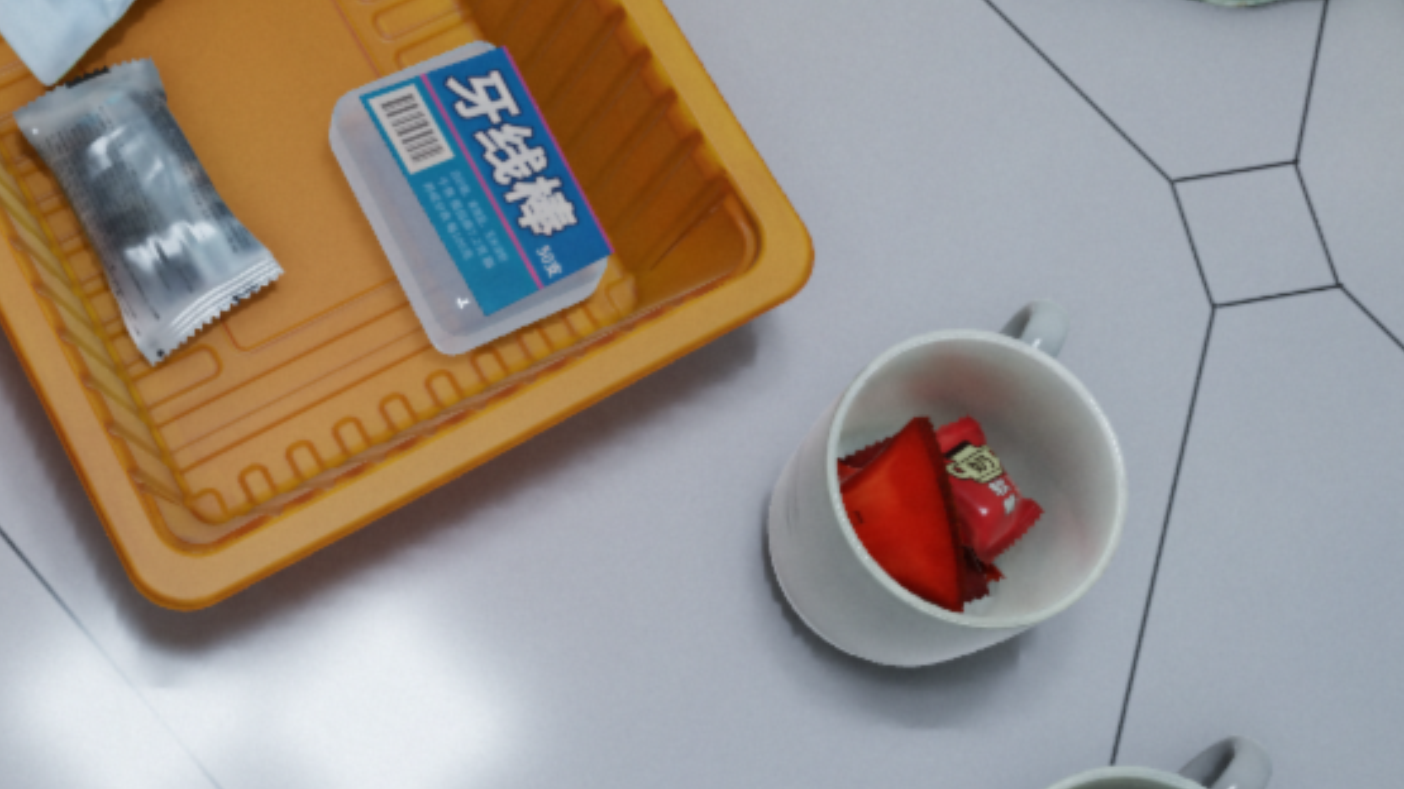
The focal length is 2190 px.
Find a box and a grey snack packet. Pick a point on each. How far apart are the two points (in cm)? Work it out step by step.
Box: at (421, 163), depth ≈ 62.1 cm
Grey snack packet: at (208, 259), depth ≈ 62.4 cm
Gap in the image plane ≈ 6.6 cm
Depth gap = 62.4 − 62.1 = 0.3 cm
Straight-line distance = √(gap in the image plane² + depth gap²) = √(6.6² + 0.3²) = 6.6 cm
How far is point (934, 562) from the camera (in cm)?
56.0
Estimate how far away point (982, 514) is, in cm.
58.5
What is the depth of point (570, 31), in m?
0.632
